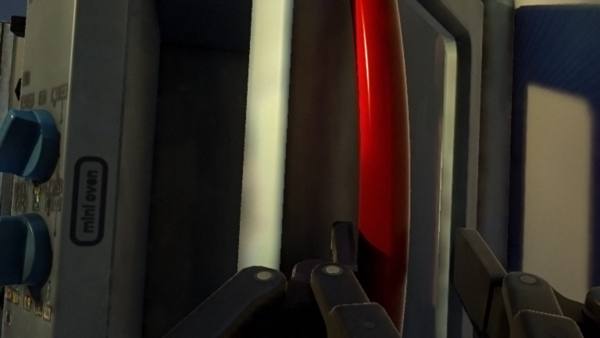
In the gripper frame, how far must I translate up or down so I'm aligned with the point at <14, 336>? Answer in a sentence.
The TCP, moving up or down in the tool frame to center on the point at <14, 336>, needs to go 9.4cm down.

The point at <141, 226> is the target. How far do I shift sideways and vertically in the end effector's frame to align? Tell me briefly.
You'd move 20.0cm left and 9.4cm down.

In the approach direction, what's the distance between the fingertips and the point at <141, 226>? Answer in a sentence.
For the fingertips to be even with the point at <141, 226>, the arm must advance 21.9cm.

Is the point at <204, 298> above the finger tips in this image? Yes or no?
No.

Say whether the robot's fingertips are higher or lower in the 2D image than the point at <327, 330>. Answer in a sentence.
In the 2D image, the robot's fingertips appear higher than the point at <327, 330>.

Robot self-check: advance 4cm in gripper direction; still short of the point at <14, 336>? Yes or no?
yes

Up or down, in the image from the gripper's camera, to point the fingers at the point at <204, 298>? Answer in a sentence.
Judging by the wrist camera, the tool tip reaches alignment with the point at <204, 298> by moving down.

